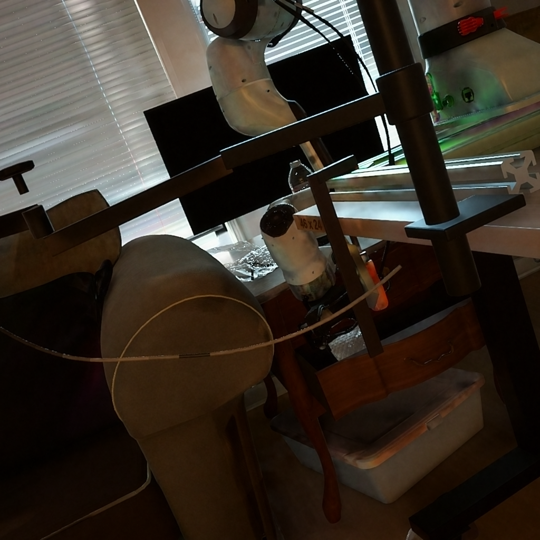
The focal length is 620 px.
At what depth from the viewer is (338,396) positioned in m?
1.172

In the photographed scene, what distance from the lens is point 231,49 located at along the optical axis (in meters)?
1.106

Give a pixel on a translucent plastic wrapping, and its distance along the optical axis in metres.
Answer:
(236, 247), 1.671 metres

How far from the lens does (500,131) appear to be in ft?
2.546

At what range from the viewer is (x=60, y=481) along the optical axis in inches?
43.86

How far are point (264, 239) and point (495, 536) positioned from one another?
0.706 m

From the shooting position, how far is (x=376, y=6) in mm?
515

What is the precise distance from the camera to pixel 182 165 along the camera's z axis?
5.361 ft

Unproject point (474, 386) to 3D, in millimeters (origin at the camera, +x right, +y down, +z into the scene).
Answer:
(472, 269, 1426)

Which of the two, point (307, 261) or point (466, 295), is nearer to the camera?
point (307, 261)

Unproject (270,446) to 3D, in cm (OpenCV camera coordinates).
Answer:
(0.2, 51.0, 178.5)

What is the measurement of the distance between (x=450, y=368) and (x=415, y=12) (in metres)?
0.914

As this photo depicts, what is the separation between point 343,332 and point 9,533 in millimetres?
630

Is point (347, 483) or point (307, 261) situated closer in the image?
point (307, 261)

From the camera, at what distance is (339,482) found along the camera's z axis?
1500mm

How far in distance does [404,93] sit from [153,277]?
626 millimetres

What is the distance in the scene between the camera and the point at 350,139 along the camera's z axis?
1.757 metres

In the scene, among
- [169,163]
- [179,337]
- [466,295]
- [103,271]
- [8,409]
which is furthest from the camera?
[169,163]
